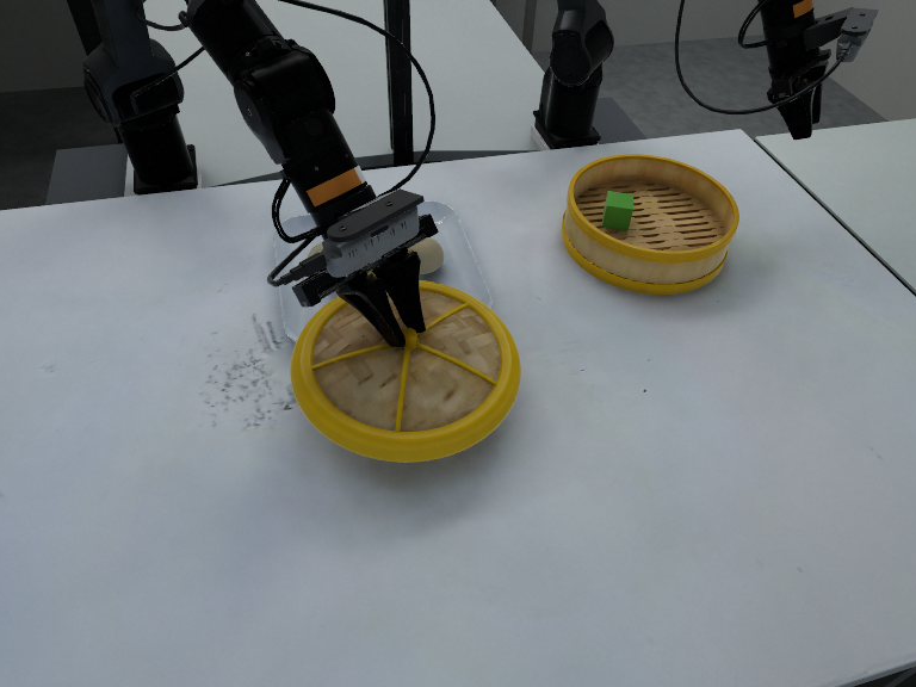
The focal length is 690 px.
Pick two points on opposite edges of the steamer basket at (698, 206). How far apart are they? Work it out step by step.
Physical span ≈ 19.5 cm
Edges: (566, 208), (730, 241)
Span in pixels = √((730 − 566)² + (241 − 208)²) = 167 px
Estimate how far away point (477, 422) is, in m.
0.604
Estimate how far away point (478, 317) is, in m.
0.689
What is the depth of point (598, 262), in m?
0.823
